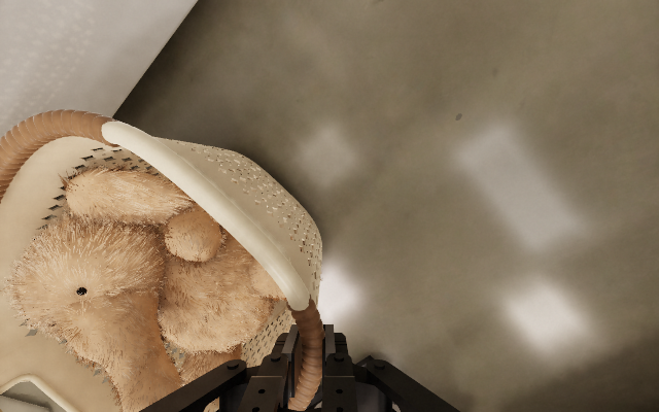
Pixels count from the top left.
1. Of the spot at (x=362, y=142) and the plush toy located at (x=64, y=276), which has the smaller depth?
the plush toy located at (x=64, y=276)
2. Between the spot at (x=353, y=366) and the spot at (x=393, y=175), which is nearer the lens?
the spot at (x=353, y=366)
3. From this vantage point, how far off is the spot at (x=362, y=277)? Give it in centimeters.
30.5 centimeters
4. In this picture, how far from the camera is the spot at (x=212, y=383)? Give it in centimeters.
11.2 centimeters
